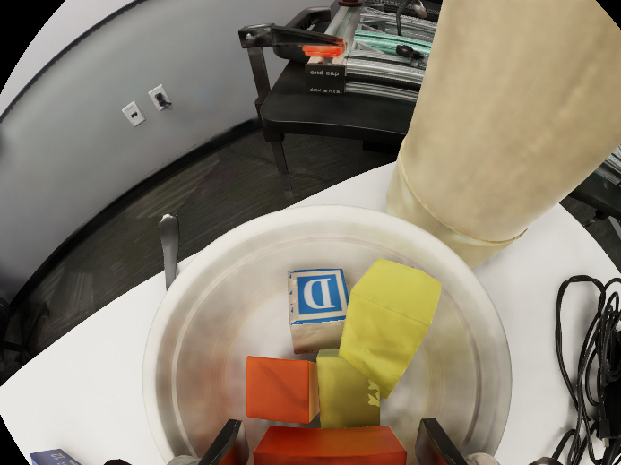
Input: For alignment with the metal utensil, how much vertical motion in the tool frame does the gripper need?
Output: You need 10.2 centimetres up.
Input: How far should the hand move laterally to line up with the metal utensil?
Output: Should be 12.7 centimetres to the left.
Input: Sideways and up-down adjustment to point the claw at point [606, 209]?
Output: Move 36.7 centimetres to the right and 14.4 centimetres up to align with point [606, 209].
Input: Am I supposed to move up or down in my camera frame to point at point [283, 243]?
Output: Up, in the image.
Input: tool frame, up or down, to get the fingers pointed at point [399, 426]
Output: To aim directly at point [399, 426], the end effector must shift, in its own frame, down.
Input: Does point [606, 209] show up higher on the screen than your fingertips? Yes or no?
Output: Yes.
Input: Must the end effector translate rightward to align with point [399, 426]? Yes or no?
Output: Yes
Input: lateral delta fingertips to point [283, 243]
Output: It comes to 2.1 centimetres to the left.
